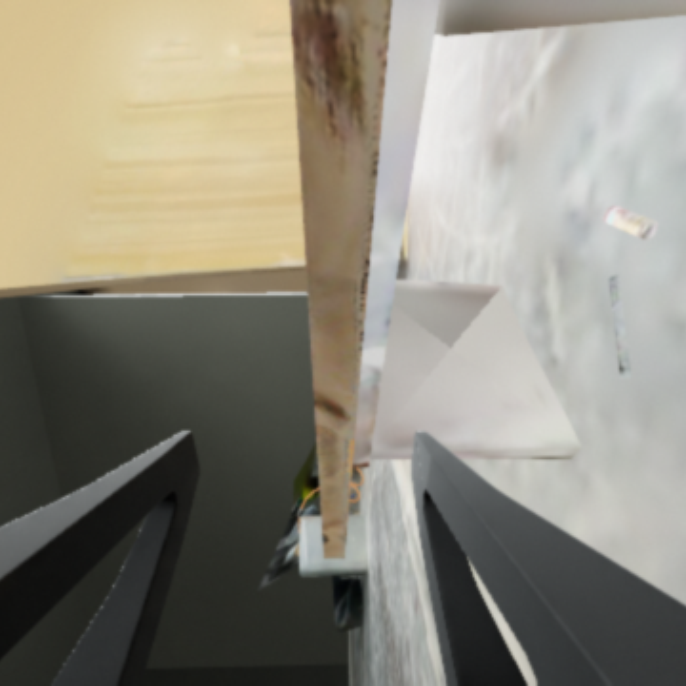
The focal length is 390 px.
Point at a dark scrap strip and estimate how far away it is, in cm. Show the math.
Pixel: (616, 282)
Opposite edges: (613, 276), (626, 378)
Size in the image = sqrt((626 - 613)^2 + (378 - 276)^2) = 103 px
True size ≈ 7.4 cm
Distance from the camera = focal length * true size / size in the image = 390 * 7.4 / 103 = 28.0 cm
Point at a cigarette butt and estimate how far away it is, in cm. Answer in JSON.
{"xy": [646, 227], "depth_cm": 25.1}
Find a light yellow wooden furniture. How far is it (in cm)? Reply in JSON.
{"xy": [353, 86], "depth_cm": 8.1}
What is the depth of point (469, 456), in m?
0.333
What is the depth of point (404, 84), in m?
0.131
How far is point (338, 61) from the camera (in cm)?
7.8
